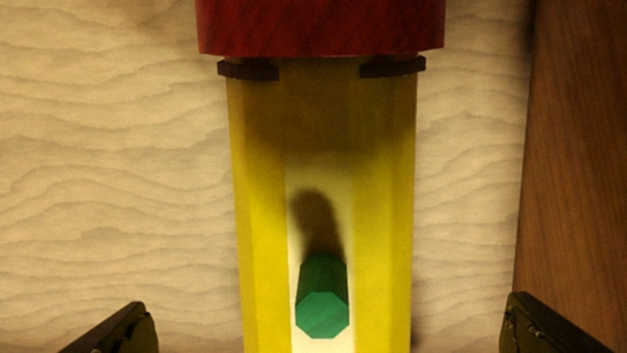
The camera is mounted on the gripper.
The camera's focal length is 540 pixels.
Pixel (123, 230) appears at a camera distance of 16.4 cm.
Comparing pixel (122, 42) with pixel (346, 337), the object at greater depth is pixel (122, 42).
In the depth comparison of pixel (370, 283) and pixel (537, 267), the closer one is pixel (370, 283).
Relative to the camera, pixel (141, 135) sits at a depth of 15.5 cm.
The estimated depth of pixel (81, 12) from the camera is 14.7 cm.
